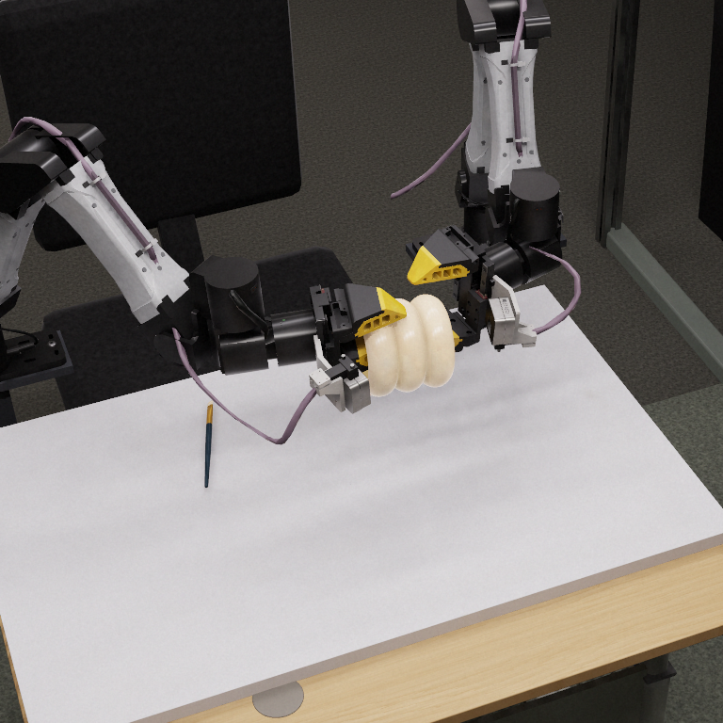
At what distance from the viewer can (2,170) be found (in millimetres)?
1612

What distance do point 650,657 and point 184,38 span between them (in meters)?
1.151

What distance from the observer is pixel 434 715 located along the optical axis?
154.7 cm

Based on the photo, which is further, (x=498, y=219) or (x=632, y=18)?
(x=632, y=18)

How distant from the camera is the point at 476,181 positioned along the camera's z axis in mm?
1992

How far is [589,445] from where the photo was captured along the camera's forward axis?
182.1 cm

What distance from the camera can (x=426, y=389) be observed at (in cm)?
191.3

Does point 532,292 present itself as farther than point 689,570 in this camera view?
Yes

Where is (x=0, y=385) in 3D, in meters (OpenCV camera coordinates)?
(-0.457, 0.030, 1.923)

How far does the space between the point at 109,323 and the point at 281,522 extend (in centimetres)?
71.0

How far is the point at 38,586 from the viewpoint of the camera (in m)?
1.679

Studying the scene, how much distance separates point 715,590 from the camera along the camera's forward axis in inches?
65.44

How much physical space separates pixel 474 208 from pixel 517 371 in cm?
25.7

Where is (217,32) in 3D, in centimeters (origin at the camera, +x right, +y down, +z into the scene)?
(-21.2, -48.6, 224.4)

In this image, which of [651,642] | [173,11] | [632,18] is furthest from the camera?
[632,18]

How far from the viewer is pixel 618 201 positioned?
3.162 metres

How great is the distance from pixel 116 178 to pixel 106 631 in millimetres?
911

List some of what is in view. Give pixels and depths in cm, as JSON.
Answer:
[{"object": "cream ribbed cup", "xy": [426, 335], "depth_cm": 164.0}]
